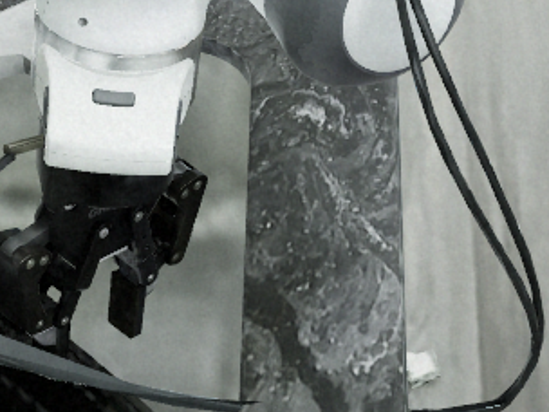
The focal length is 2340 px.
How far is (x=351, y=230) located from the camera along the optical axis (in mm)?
1284

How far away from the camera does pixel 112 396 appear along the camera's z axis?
1.329 metres

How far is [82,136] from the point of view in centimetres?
115.7

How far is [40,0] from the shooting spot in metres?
1.194

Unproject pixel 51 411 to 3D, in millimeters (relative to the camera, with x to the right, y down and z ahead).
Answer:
(-131, 120, 1380)

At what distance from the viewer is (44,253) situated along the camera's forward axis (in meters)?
1.245

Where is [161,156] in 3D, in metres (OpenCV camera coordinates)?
(-0.056, -0.025, 1.162)

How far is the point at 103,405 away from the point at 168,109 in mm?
234

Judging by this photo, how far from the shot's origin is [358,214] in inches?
50.91

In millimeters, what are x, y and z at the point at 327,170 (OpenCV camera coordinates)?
(30, -20, 1318)

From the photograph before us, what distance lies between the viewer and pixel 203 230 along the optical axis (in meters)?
1.484

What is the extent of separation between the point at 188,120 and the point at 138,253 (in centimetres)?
17.3

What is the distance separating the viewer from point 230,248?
1.469 m

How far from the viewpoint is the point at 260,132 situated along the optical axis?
1341 millimetres
